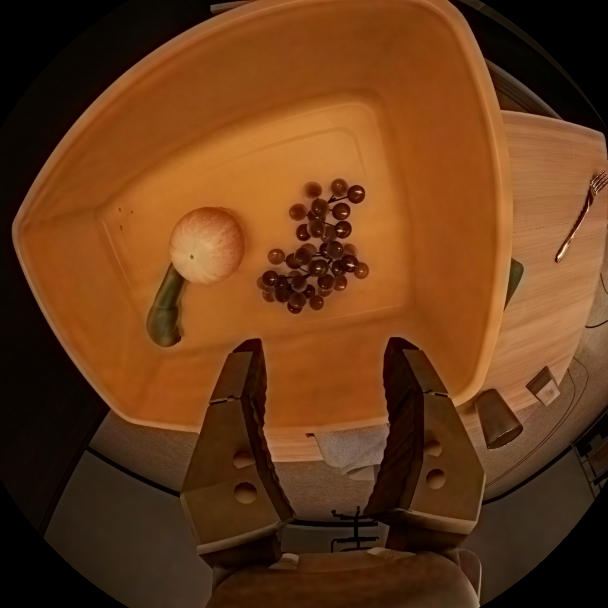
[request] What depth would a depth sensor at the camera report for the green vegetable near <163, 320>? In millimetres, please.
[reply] 256 mm
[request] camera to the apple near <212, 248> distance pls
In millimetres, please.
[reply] 178 mm
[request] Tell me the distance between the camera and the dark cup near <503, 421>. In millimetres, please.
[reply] 264 mm
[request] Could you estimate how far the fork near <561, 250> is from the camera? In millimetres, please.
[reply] 194 mm
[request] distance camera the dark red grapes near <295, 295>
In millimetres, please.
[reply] 237 mm
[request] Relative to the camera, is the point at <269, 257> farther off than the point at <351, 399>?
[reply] yes
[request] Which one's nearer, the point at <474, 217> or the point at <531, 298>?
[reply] the point at <474, 217>
